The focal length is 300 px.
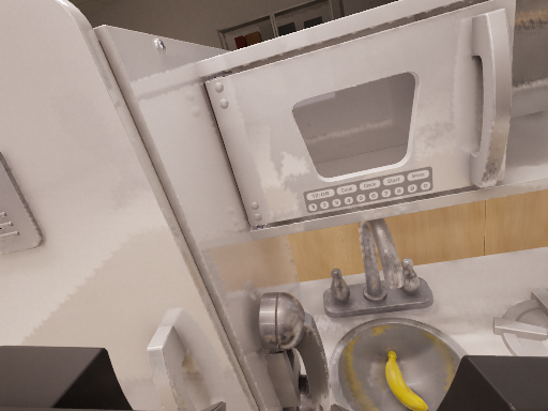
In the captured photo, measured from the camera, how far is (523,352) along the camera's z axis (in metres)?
0.318

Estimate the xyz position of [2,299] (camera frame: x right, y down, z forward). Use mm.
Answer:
(-173, 60, 189)

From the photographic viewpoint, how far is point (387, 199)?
10.07 inches

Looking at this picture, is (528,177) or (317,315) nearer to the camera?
(528,177)

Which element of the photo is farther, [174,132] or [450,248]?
[450,248]

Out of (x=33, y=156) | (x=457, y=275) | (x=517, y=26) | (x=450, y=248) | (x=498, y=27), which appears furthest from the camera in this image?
(x=450, y=248)

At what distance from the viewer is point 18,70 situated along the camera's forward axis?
0.128 m

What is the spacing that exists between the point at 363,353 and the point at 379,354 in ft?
0.075

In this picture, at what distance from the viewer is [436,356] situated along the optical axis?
0.369m

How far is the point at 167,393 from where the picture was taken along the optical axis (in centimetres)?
17.4

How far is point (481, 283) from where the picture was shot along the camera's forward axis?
1.385ft

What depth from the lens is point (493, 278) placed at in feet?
1.388

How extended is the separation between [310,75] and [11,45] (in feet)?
0.558

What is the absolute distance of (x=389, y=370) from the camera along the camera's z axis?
1.248 ft

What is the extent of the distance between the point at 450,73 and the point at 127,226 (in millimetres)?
234

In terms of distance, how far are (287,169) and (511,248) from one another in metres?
1.051

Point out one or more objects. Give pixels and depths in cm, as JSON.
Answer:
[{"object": "gray handset", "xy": [277, 331], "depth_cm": 22.8}, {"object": "faucet", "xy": [383, 303], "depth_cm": 42.0}, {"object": "microwave door", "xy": [306, 116], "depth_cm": 24.1}, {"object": "tap spout", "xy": [381, 230], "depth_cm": 30.8}, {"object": "tap knob", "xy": [337, 280], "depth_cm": 41.3}, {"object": "yellow banana", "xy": [398, 382], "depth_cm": 36.8}]

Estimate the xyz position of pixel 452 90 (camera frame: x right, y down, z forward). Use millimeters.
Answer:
(129, -84, 216)
